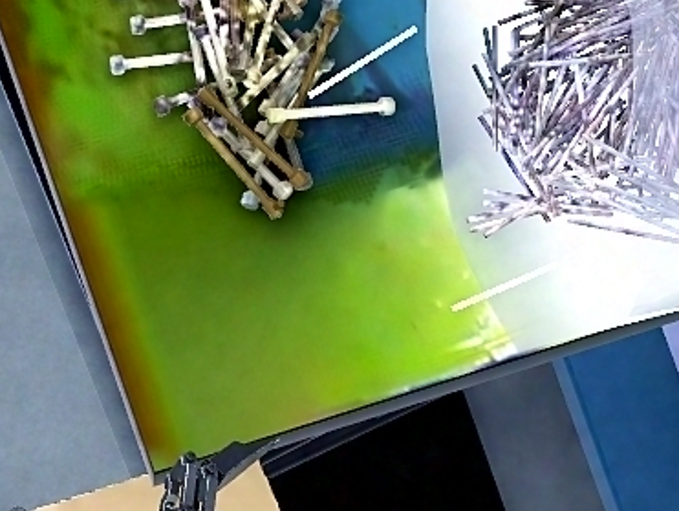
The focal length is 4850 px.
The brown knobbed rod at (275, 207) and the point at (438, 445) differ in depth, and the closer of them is the brown knobbed rod at (275, 207).
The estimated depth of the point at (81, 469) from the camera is 3.44 m.
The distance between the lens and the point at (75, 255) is 2.91 m.
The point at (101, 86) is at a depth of 2.93 m.
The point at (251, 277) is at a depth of 2.90 m.
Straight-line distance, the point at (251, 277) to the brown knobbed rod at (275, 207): 0.04 m.
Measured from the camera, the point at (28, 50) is 2.93 m away.
